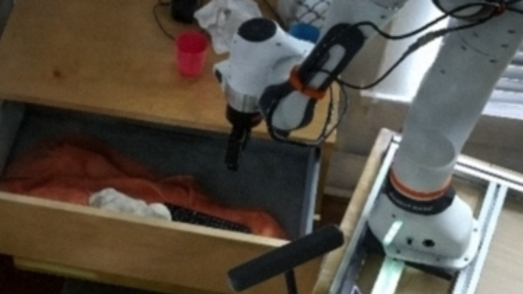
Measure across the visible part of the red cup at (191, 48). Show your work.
Real size ~ 10.3 cm
Endpoints: (191, 32), (191, 77)
Size in pixels = 77 - 32 = 45 px
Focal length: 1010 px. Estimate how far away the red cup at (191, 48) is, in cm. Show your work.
Distance from the camera = focal length * real size / size in pixels = 1010 * 10.3 / 45 = 231.2 cm
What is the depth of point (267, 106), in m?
1.77
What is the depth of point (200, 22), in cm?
242.5
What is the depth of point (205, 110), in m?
2.27
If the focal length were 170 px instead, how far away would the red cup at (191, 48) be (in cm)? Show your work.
Distance from the camera = focal length * real size / size in pixels = 170 * 10.3 / 45 = 38.9 cm
